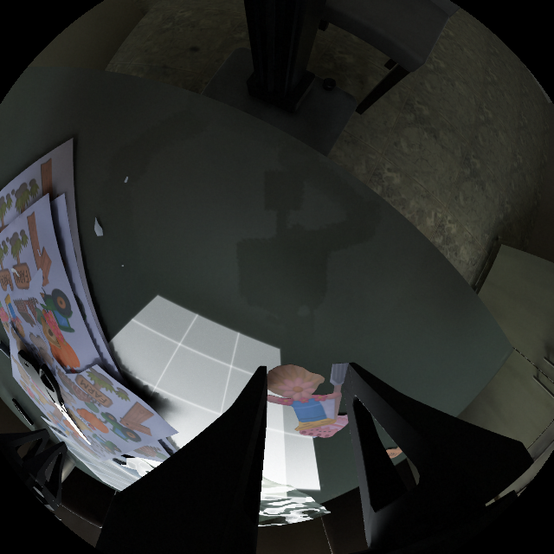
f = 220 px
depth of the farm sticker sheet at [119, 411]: 15 cm
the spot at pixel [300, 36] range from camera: 22 cm
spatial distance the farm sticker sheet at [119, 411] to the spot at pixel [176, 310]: 14 cm
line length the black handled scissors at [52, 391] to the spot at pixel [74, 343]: 11 cm
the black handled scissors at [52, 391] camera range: 13 cm
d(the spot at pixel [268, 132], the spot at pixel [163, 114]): 6 cm
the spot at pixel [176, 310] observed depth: 12 cm
